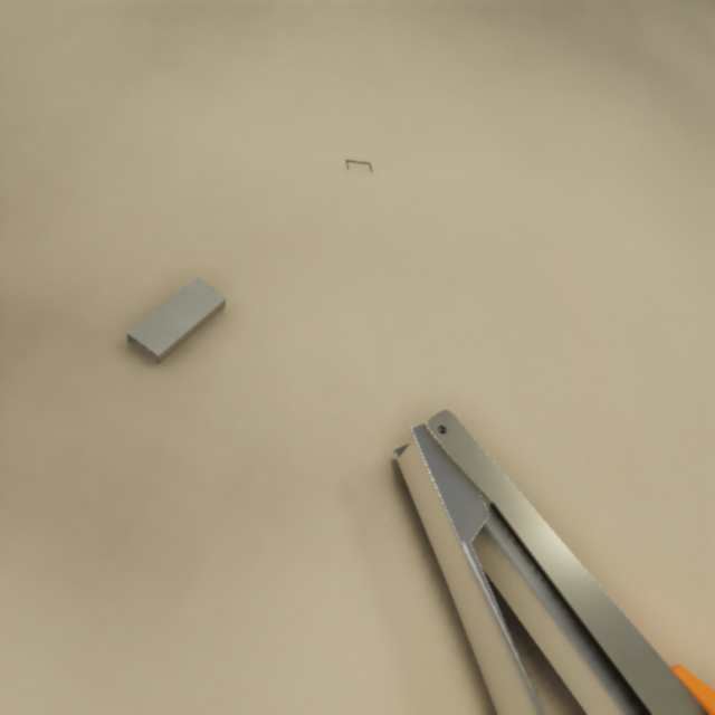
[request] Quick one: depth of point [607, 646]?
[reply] I'd say 12.0 cm.
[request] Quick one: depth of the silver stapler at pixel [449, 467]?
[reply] I'd say 13.4 cm.
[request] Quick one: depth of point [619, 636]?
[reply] I'd say 12.2 cm.
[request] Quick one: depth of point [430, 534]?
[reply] I'd say 13.6 cm.
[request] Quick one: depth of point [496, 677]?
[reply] I'd say 11.9 cm.
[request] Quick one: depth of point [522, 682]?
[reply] I'd say 11.2 cm.
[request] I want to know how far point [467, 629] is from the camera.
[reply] It's roughly 12.7 cm from the lens.
